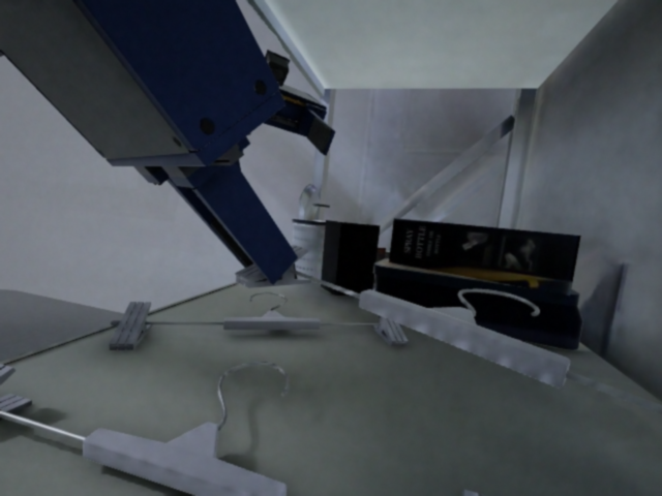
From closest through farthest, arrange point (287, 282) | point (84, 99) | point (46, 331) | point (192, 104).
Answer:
point (192, 104), point (84, 99), point (287, 282), point (46, 331)

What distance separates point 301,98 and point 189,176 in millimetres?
293

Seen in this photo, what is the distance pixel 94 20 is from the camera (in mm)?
85

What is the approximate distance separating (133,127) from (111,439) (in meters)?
0.141

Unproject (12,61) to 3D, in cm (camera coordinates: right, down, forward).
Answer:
(-17.3, -10.1, 17.3)

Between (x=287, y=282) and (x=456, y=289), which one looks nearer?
(x=287, y=282)

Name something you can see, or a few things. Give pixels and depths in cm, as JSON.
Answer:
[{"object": "clip hanger", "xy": [410, 314], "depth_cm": 15.9}]

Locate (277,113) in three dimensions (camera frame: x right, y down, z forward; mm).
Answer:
(-66, -167, 394)

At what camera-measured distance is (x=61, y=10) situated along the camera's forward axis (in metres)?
0.093

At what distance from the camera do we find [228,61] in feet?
0.359

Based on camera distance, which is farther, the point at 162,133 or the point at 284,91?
the point at 284,91

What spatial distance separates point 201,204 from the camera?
200 mm

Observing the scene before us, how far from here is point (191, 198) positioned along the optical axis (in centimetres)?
19.5

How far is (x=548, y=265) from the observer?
35.8 centimetres

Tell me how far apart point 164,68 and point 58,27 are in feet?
0.136

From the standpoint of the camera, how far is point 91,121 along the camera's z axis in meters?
0.163

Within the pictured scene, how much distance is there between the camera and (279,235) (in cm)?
21.2
